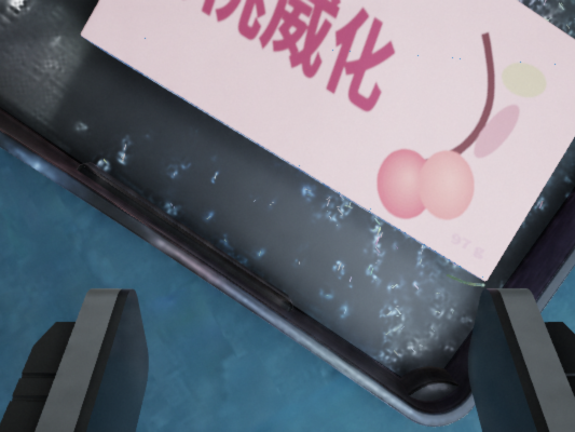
Between the spot at pixel x=565, y=158 and the spot at pixel x=351, y=42, the one that lies farther from the camera is the spot at pixel x=565, y=158.
From the camera's viewpoint, the closer of the spot at pixel x=425, y=241 and the spot at pixel x=58, y=271 is the spot at pixel x=425, y=241.
The camera is separated from the spot at pixel x=370, y=295 by 31.2 centimetres.
The spot at pixel x=559, y=210 has a depth from the camera of 31.3 centimetres.
From where the picture was taken, the spot at pixel x=512, y=429 is about 9.7 centimetres away.
